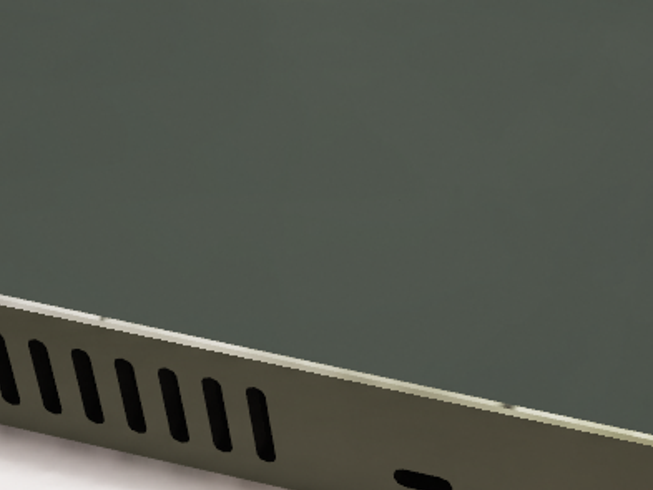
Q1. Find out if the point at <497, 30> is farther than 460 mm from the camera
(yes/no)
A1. No.

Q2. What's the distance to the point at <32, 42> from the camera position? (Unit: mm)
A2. 319

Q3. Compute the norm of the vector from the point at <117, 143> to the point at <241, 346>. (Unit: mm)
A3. 38

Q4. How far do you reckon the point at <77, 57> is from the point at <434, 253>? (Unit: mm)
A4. 56

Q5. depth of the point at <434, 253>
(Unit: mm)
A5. 288

